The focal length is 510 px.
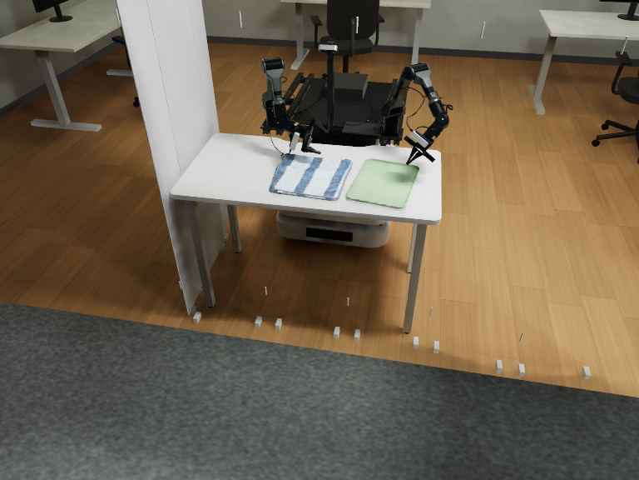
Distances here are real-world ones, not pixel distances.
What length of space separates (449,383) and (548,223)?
1.539 m

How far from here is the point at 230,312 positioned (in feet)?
8.875

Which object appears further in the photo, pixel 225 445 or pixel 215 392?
pixel 215 392

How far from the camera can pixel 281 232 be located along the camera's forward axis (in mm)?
3089

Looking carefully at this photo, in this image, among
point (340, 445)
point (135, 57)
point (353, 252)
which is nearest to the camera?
point (135, 57)

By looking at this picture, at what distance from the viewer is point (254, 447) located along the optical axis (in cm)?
209.3

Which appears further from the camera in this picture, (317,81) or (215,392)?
(317,81)

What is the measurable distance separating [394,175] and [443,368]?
36.98 inches

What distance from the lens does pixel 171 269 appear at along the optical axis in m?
2.985

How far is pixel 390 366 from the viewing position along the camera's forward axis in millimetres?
2416

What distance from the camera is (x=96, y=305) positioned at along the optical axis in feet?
9.040

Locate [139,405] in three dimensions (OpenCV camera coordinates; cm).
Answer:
(-80.0, 73.3, 225.6)

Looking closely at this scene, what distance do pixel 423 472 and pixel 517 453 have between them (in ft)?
1.317

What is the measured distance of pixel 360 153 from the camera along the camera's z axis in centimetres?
252.6

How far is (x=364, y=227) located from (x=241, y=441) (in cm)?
138.4

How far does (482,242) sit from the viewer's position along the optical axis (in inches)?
124.65

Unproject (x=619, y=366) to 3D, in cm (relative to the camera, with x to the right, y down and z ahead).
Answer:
(142.6, 59.9, 241.5)

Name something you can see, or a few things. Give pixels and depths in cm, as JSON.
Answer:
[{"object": "green tray", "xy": [385, 185], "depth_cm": 228.5}]
